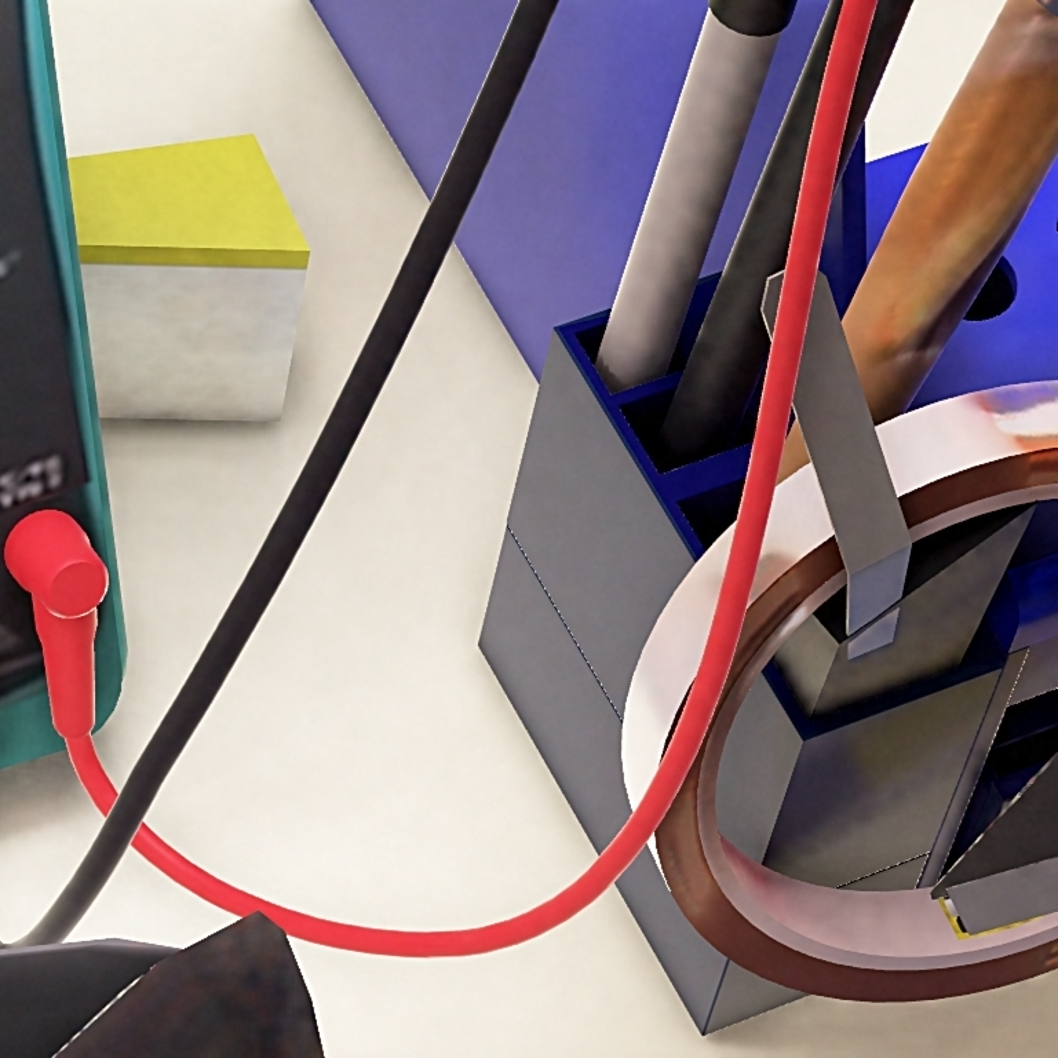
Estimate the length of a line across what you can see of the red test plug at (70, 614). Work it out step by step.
Actual size: about 2.5 cm
Edges: (40, 511), (94, 697)
Apparent size = sqrt((94 - 40)^2 + (697 - 511)^2) = 194 px
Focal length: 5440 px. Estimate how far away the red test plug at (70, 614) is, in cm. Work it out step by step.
Distance from the camera = focal length * actual size / apparent size = 5440 * 2.5 / 194 = 70.1 cm
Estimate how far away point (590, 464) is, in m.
0.69
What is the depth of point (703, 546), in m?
0.68
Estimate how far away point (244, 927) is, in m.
0.20
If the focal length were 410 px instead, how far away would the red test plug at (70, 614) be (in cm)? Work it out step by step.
Distance from the camera = focal length * actual size / apparent size = 410 * 2.5 / 194 = 5.3 cm
